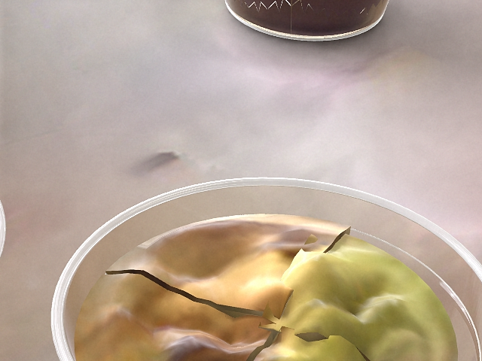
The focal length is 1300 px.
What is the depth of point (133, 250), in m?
0.455
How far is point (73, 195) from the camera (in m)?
0.610
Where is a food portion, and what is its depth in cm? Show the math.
Pixel: (345, 285)
Opposite edges: (282, 281), (448, 316)
Apparent span = sqrt((448 - 282)^2 + (316 - 281)^2) = 170 px
Actual span: about 5.7 cm
Depth = focal length * actual span / apparent span = 1300 * 5.7 / 170 = 43.6 cm
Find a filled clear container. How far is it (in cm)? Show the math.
Pixel: (291, 17)
Opposite edges: (237, 20), (380, 20)
Apparent span = 380 - 237 = 143 px
Actual span: about 8.3 cm
Depth = focal length * actual span / apparent span = 1300 * 8.3 / 143 = 75.5 cm
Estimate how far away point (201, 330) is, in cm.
42.2
